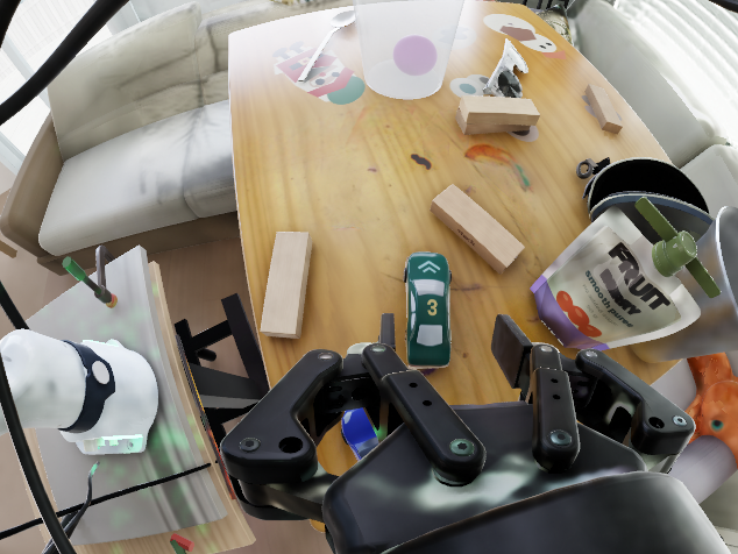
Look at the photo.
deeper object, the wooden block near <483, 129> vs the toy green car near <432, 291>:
The wooden block.
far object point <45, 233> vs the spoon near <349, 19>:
Point <45, 233>.
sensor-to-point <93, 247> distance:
45.7 inches.
